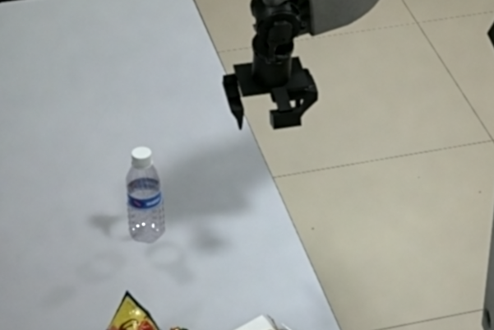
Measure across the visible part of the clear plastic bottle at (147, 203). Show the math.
Real size ≈ 5.7 cm
Edges: (127, 205), (163, 203)
Size in pixels = √((163 - 127)² + (205 - 203)²) = 36 px
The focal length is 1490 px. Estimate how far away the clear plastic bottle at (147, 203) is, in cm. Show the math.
Distance from the camera = focal length · real size / size in pixels = 1490 · 5.7 / 36 = 235.9 cm
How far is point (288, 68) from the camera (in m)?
2.200
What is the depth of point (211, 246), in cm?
238.9
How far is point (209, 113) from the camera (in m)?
2.678
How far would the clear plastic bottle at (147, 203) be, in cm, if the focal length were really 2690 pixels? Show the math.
Distance from the camera = focal length · real size / size in pixels = 2690 · 5.7 / 36 = 425.9 cm
